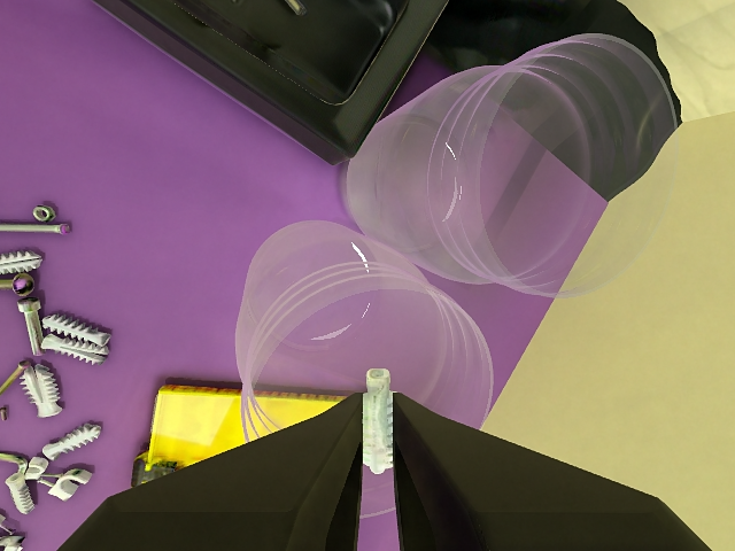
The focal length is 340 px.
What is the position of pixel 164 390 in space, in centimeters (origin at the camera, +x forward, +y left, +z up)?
(21.7, 12.9, -7.3)

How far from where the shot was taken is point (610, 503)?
0.029m

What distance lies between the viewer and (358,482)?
0.082 metres

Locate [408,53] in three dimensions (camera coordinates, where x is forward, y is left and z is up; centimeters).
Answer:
(18.9, -2.3, 12.5)

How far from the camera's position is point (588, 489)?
3.2 centimetres

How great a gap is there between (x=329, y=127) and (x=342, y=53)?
60 mm

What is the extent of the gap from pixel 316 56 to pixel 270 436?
0.217 metres

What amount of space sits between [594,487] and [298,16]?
244 millimetres

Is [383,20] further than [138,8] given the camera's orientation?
Yes

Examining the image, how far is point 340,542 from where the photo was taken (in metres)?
0.071

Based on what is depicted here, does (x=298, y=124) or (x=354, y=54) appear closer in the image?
(x=298, y=124)

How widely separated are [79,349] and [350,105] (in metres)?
0.211

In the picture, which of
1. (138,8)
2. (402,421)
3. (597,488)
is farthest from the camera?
(138,8)

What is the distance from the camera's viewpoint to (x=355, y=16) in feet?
0.665

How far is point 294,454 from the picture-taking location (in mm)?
44

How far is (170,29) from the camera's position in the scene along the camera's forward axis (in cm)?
15.9

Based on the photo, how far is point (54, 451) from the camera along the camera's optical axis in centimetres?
21.0

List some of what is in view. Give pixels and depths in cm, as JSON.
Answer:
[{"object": "empty clear jar", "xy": [488, 188], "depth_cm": 22.0}, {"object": "round headed bolt", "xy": [25, 285], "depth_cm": 18.5}]
